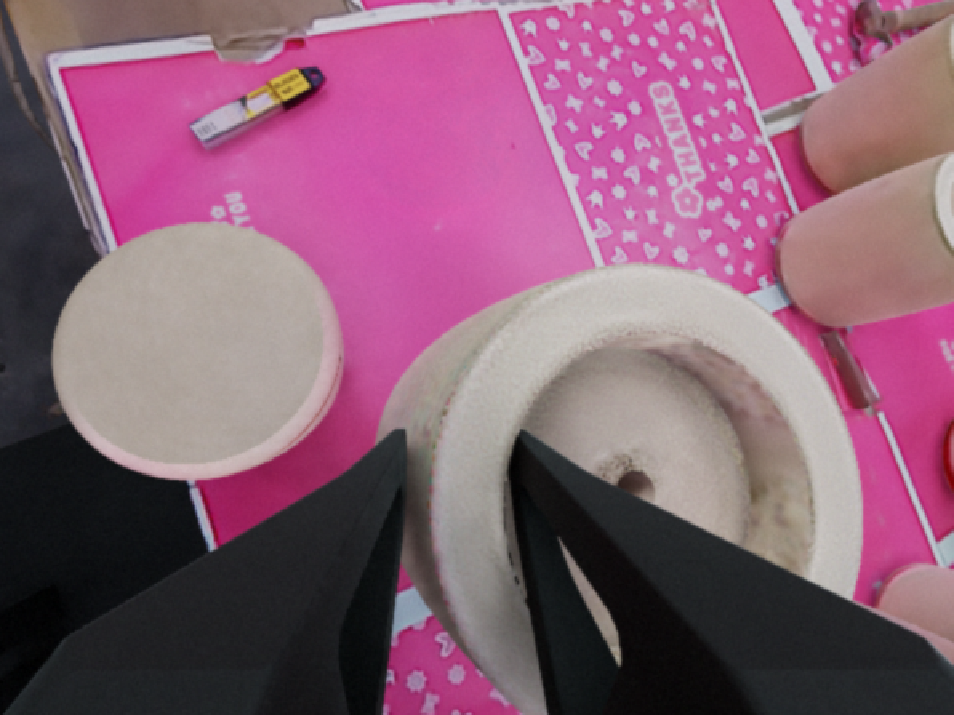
### Could you tell me how far to the left or right the pale cylinder at (176, 343) is from the fingers? In meters, please.
Left 0.141 m

